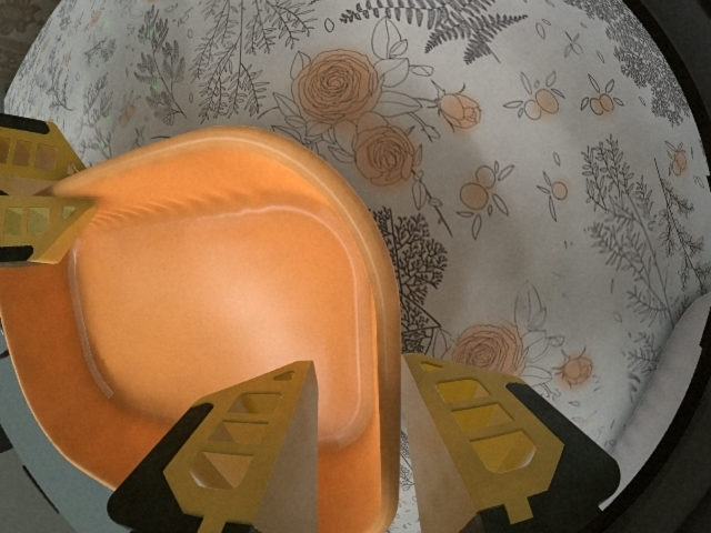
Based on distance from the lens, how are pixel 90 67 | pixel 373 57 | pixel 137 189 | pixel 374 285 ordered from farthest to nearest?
pixel 90 67 → pixel 373 57 → pixel 137 189 → pixel 374 285

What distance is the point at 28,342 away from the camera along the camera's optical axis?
0.422 feet

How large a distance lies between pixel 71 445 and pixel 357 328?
213 millimetres

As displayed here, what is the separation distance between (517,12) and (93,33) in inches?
12.27

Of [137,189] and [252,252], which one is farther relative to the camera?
[252,252]

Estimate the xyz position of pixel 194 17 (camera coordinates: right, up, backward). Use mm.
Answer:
(-99, 154, -135)

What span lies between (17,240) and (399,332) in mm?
143

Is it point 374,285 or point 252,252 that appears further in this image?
point 252,252

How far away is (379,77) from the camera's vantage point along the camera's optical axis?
127 mm

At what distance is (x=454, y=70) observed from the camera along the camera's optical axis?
12.1 centimetres

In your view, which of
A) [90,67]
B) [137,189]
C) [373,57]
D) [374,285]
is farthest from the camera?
[90,67]

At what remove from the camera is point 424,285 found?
0.139 m

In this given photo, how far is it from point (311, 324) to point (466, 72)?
0.451 ft

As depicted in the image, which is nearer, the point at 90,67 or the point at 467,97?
the point at 467,97

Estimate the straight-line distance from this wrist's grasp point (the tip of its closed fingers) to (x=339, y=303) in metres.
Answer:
0.048

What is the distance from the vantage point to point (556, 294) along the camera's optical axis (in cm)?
12.9

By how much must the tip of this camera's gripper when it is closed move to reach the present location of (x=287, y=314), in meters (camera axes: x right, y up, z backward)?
(-0.033, 0.010, -0.049)

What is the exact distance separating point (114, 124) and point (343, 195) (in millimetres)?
198

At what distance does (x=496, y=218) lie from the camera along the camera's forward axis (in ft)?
0.423

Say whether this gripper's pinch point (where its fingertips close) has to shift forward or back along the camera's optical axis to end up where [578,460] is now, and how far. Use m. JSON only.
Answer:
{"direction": "back", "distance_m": 0.060}

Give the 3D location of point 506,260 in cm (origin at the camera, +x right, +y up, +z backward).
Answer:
(6.7, 0.3, -13.1)

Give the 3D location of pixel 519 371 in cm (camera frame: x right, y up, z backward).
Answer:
(8.2, -5.2, -13.7)

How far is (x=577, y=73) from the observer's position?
0.357 ft

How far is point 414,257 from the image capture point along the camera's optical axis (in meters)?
0.138

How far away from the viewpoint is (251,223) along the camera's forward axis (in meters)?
0.141

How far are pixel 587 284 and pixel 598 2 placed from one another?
16.3 cm

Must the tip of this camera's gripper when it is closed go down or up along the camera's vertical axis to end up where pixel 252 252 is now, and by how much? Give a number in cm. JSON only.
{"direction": "up", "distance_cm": 3.9}
